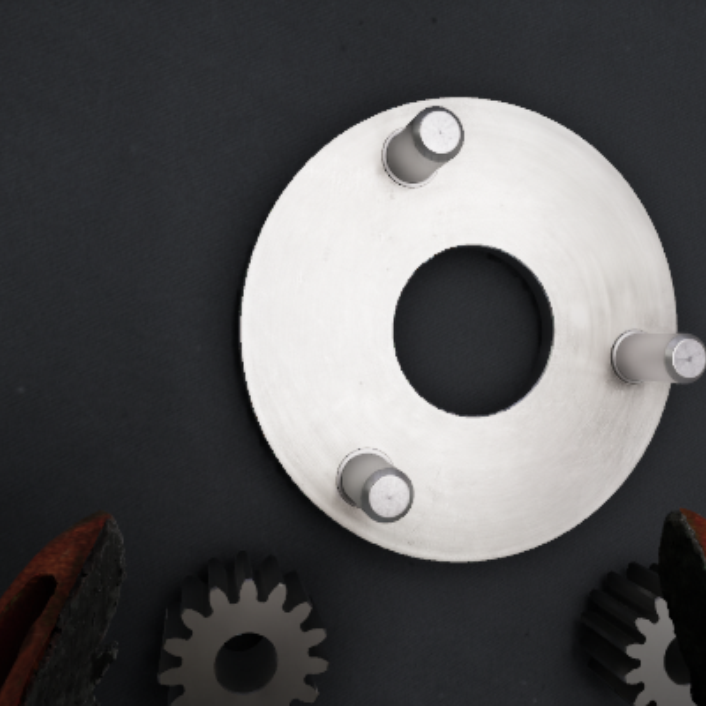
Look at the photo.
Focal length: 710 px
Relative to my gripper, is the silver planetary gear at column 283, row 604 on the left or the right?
Left
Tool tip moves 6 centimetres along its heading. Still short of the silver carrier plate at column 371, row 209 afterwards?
Yes
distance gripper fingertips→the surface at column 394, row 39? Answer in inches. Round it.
Around 6 inches
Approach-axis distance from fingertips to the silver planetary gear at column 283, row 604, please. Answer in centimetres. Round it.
Around 5 centimetres
